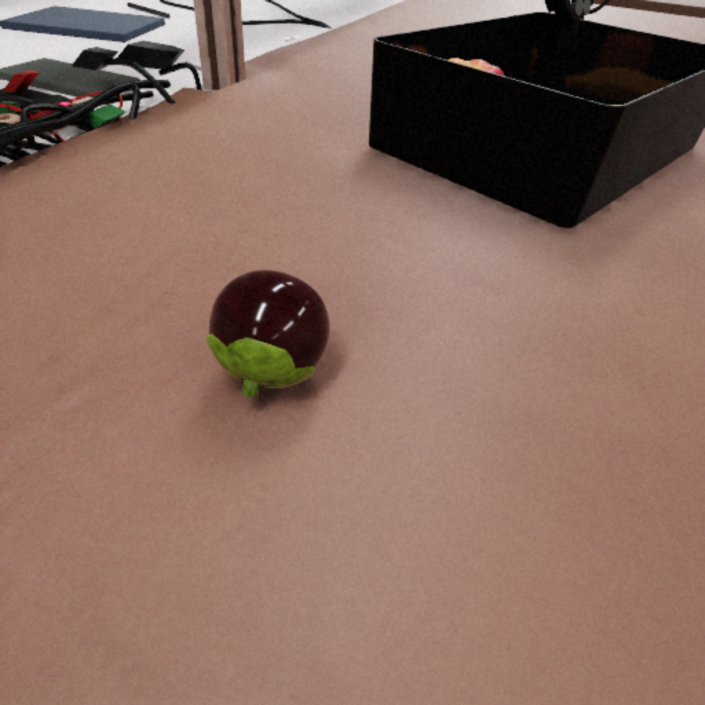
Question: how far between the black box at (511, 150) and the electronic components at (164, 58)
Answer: 43.4 centimetres

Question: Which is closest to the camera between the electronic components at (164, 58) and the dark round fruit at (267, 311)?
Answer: the dark round fruit

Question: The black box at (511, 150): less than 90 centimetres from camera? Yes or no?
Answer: yes

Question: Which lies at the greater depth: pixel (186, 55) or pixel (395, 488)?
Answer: pixel (186, 55)

